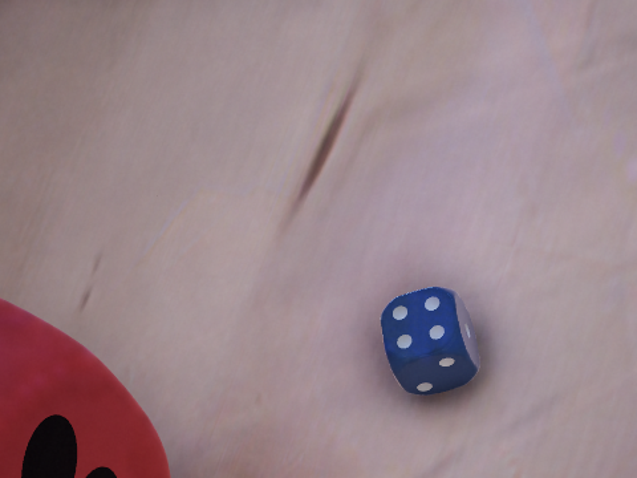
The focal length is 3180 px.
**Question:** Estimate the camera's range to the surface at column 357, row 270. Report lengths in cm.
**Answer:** 58.0 centimeters or so.

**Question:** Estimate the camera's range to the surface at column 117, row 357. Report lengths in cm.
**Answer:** 58.8 centimeters, roughly.

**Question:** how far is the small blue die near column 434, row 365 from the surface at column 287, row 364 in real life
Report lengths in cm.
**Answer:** My estimate is 3.4 centimeters.

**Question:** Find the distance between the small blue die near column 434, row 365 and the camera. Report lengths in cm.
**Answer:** 55.1 centimeters, roughly.

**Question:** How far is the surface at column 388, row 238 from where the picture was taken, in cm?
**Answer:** Around 58.1 centimeters.

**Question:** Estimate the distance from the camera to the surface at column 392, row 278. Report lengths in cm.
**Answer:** 57.6 centimeters, roughly.

